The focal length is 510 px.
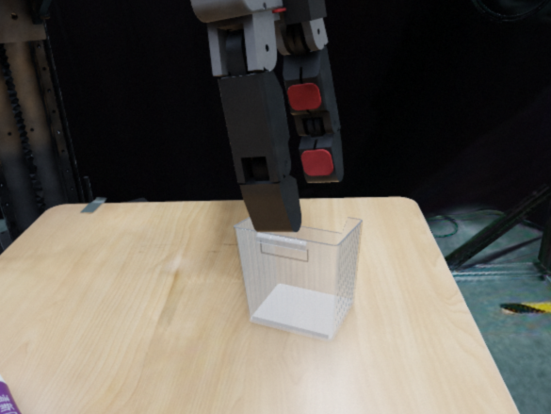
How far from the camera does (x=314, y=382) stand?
1.537 feet

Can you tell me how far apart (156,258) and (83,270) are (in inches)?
3.59

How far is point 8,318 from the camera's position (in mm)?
582

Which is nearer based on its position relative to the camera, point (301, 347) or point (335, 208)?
point (301, 347)

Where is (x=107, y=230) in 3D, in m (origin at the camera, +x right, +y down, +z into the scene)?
(-0.245, 0.035, 0.766)

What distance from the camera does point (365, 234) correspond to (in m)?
0.72

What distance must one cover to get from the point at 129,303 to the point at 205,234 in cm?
17.5

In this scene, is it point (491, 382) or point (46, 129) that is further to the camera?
point (46, 129)

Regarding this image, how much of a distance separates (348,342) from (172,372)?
0.17 metres

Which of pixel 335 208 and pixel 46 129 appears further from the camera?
pixel 46 129

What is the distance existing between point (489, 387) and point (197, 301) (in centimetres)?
31.9

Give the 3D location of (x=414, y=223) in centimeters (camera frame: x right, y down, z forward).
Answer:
(20.4, 2.3, 74.4)

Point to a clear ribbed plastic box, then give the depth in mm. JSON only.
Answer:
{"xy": [281, 294], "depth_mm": 516}

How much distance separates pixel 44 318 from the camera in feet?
1.90

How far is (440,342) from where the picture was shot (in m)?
0.51

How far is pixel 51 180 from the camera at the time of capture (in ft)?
3.56

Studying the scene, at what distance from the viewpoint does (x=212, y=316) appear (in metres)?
0.57

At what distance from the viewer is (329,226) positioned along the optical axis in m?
0.74
